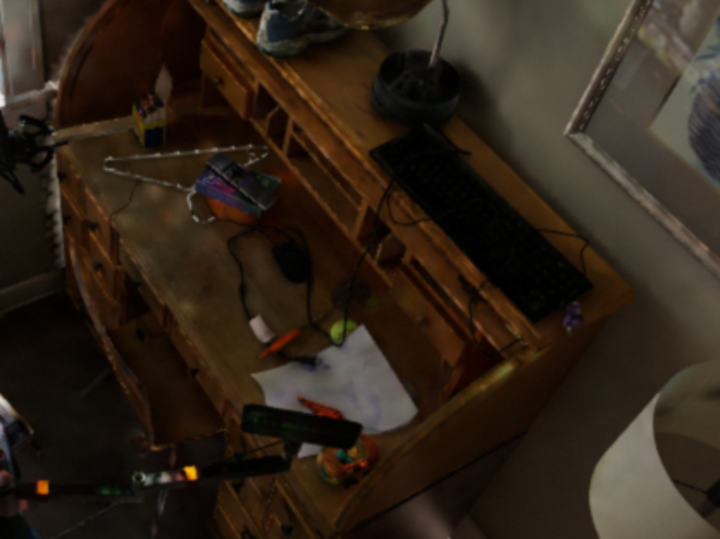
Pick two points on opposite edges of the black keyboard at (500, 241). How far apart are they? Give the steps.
Actual size ≈ 37.9 cm
Opposite edges: (417, 157), (564, 305)
Size in the image = sqrt((564 - 417)^2 + (305 - 157)^2) = 209 px
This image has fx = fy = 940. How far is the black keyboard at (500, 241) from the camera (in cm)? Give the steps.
Depth = focal length * actual size / size in the image = 940 * 37.9 / 209 = 170.5 cm
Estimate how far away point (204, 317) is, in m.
2.02
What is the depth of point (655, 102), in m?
1.46
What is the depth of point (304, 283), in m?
2.10
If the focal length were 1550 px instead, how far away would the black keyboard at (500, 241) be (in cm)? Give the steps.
Depth = focal length * actual size / size in the image = 1550 * 37.9 / 209 = 281.1 cm
